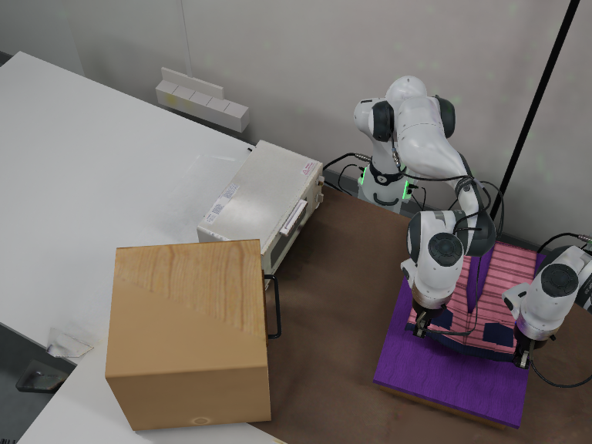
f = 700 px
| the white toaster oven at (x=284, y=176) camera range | 6.5 feet |
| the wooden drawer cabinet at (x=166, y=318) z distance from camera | 5.1 feet |
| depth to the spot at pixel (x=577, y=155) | 8.1 feet |
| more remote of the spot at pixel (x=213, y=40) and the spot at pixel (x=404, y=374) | the spot at pixel (x=213, y=40) |
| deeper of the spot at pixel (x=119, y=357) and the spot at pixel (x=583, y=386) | the spot at pixel (x=583, y=386) |
